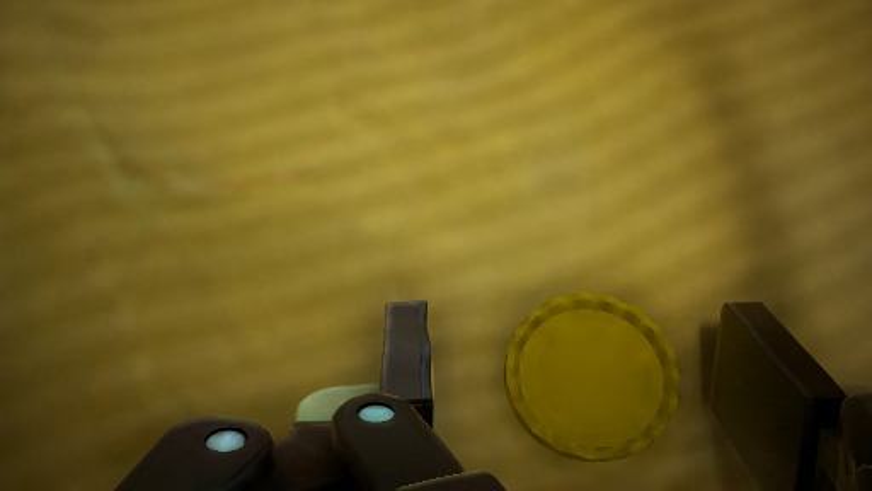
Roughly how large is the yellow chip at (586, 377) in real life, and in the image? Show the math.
Physical span ≈ 3.2 cm
Opposite edges: (504, 377), (679, 377)
Span in pixels = 679 - 504 = 175 px
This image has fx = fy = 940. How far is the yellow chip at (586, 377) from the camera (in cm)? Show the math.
Distance = focal length · physical span / span in pixels = 940 · 3.2 / 175 = 17.2 cm
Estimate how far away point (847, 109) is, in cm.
19.8
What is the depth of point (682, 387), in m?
0.175
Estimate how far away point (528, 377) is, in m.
0.172
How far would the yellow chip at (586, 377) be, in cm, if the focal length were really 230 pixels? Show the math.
Distance = focal length · physical span / span in pixels = 230 · 3.2 / 175 = 4.2 cm
